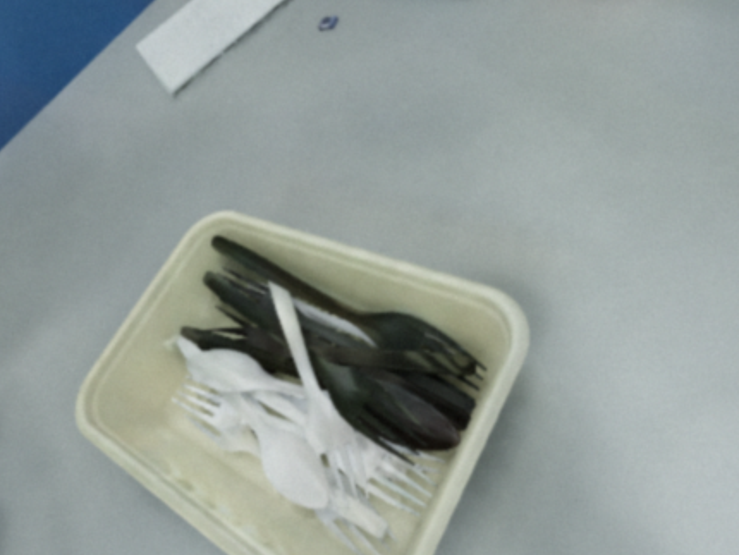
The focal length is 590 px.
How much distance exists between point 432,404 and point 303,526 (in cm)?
8.4

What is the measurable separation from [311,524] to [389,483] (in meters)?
0.044

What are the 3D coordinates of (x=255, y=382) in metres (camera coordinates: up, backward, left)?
(-0.058, -0.317, 0.063)

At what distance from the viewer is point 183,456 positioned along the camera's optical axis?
310 mm

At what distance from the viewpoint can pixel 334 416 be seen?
29.2 centimetres

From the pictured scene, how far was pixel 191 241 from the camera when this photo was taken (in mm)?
358

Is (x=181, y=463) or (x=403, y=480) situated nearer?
(x=403, y=480)

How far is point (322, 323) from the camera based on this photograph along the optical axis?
0.335m

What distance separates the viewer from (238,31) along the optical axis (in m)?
0.555

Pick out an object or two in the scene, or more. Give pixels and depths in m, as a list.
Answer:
- black plastic utensil (439, 423): 0.267 m
- black plastic cutlery (366, 322): 0.308 m
- black plastic fork (360, 389): 0.285 m

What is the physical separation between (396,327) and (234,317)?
0.376 feet

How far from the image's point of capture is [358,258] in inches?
11.81

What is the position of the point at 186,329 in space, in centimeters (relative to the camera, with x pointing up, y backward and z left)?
(-3.2, -34.6, 11.1)

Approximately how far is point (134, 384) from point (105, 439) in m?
0.046

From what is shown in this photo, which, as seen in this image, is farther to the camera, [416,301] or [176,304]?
[176,304]

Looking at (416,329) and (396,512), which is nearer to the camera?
(396,512)

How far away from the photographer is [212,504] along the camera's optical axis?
0.885ft

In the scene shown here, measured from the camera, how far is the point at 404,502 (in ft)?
0.912
